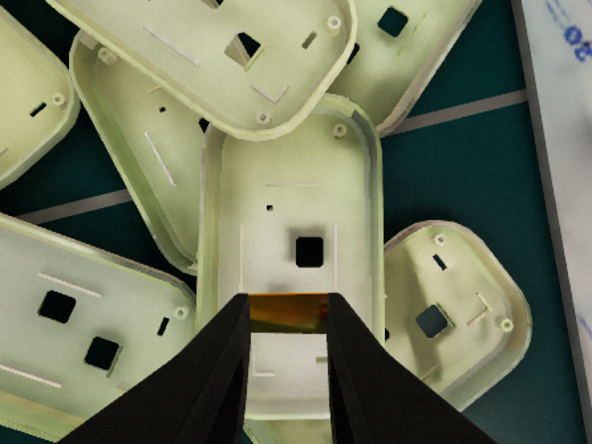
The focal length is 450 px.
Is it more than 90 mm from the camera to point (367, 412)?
no
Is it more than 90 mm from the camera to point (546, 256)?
yes
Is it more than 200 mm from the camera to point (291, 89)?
no
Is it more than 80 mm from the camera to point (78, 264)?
yes
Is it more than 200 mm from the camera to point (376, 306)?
no
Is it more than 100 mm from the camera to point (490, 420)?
yes
